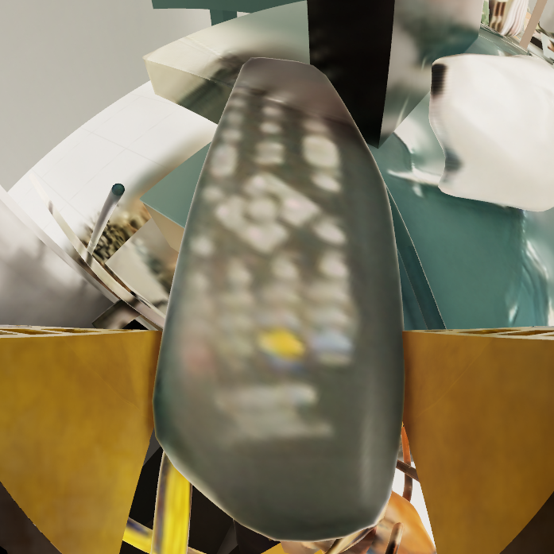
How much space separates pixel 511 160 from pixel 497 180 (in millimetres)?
14

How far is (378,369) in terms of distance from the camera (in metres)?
0.064

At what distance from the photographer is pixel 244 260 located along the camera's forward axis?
0.075 m

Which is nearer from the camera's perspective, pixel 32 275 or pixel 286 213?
pixel 286 213

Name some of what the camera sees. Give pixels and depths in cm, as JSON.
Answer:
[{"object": "white cloth", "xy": [478, 102], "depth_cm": 10.2}, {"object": "dark grey remote", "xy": [280, 385], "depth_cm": 6.3}]

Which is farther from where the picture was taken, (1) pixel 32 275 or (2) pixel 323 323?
(1) pixel 32 275

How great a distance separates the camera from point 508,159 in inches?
3.89

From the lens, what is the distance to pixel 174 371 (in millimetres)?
64

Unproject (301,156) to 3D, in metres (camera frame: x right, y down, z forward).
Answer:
(0.008, -0.037, 0.089)

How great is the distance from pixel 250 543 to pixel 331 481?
0.621 ft

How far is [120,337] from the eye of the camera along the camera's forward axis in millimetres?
54

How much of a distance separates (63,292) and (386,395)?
243 millimetres

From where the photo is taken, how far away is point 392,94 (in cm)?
11.3

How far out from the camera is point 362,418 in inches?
2.36

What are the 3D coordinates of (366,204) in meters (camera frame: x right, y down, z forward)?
(0.025, -0.021, 0.082)

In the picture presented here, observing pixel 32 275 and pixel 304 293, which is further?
pixel 32 275

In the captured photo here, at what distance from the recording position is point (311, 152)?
0.293ft
